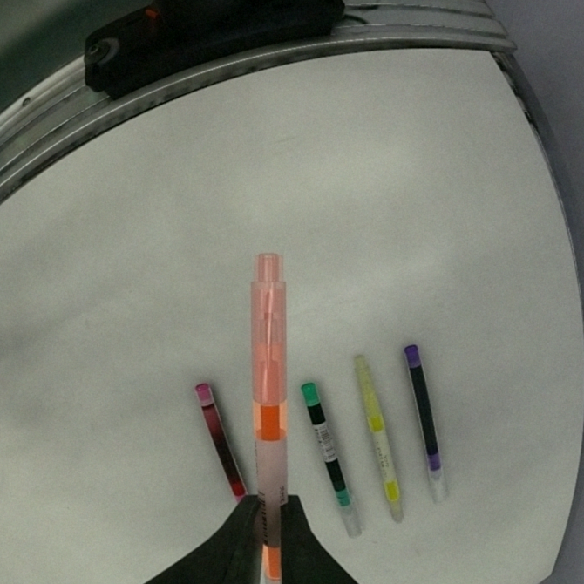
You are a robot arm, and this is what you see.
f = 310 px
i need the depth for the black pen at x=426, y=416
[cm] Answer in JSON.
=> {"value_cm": 18.6}
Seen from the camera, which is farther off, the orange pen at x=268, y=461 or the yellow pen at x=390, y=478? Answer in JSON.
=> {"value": "yellow pen"}
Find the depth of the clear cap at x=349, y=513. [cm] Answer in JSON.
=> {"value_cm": 18.7}
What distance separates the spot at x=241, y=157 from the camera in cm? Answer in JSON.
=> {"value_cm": 19.0}
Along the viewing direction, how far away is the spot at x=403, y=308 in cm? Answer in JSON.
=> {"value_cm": 19.5}
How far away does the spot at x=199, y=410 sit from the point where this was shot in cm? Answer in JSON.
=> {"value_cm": 19.5}
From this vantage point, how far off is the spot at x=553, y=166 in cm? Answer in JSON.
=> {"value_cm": 20.6}
